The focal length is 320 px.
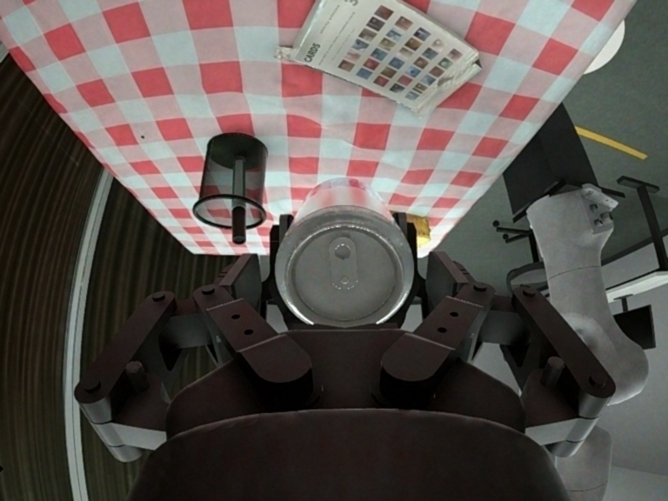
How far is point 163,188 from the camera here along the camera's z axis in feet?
1.544

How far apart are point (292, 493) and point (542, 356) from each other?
3.38 inches

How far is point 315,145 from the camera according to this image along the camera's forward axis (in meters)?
0.387

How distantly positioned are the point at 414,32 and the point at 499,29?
0.080 metres

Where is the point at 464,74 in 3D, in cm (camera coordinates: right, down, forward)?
(12.5, -16.8, 25.6)

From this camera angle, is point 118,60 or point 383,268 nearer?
point 383,268

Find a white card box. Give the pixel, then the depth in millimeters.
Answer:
[435,57], 241 millimeters

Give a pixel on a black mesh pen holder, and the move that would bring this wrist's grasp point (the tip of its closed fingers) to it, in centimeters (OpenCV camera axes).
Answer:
(234, 154), offset (-12.1, -12.0, 19.1)

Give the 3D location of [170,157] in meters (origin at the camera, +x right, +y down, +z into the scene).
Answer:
(-0.230, -0.130, 0.394)

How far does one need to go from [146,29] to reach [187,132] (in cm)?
15.6

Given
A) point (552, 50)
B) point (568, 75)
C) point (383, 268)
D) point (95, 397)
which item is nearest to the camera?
point (95, 397)

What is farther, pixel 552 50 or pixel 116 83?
pixel 116 83

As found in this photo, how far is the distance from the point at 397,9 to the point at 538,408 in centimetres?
26.4

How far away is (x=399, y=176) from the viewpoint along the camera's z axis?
444 mm

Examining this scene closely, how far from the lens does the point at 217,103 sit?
0.989 feet

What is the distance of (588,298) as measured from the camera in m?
0.406

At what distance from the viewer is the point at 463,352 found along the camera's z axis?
3.50 inches

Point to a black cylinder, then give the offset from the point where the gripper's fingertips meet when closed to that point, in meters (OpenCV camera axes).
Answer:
[240,236], offset (-0.098, -0.022, 0.151)

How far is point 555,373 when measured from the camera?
0.064 metres

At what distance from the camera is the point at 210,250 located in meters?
0.751
